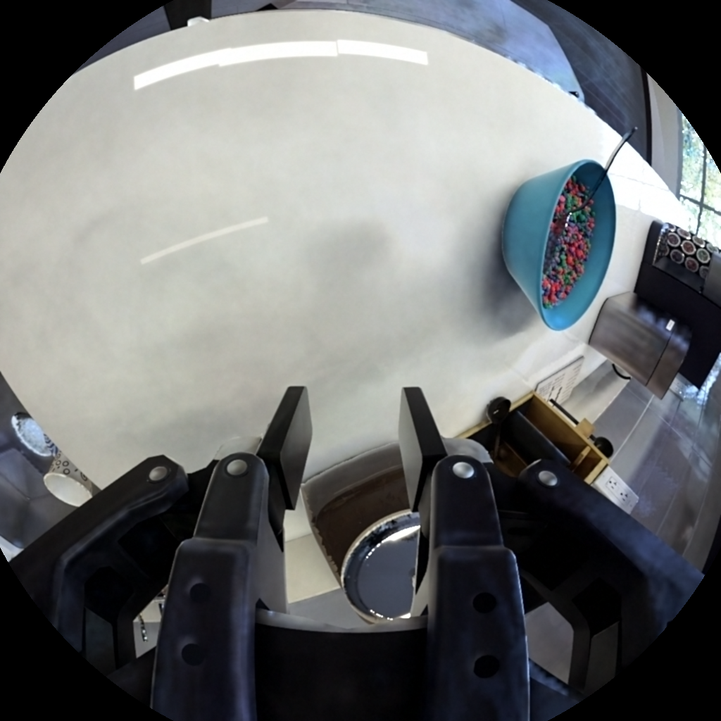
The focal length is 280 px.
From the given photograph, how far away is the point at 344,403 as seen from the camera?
25.8 centimetres

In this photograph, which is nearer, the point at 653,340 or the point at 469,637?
the point at 469,637

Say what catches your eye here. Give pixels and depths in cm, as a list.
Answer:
- blue bowl (523, 206): 18.2 cm
- black coffee scoop (498, 413): 39.3 cm
- metal spoon (553, 239): 19.0 cm

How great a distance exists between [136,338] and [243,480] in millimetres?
167

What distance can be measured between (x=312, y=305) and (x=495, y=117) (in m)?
0.227

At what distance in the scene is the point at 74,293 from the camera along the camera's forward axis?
110 millimetres

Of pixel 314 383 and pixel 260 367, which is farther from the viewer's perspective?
pixel 314 383

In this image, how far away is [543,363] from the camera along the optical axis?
40.5 cm

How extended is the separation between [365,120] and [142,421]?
0.278 meters

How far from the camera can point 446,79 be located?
0.411ft

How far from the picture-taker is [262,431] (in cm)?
23.7

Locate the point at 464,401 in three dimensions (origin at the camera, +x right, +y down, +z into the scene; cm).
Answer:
(13.6, 5.4, 34.7)

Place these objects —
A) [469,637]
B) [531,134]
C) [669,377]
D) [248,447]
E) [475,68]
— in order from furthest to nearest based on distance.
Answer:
1. [669,377]
2. [531,134]
3. [475,68]
4. [248,447]
5. [469,637]

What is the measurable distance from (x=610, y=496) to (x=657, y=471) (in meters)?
0.193

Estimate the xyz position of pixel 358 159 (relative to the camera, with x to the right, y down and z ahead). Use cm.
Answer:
(-0.1, -12.9, 14.7)

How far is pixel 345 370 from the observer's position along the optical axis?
238 millimetres

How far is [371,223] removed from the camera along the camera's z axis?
0.176 metres

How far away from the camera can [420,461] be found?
6.1cm
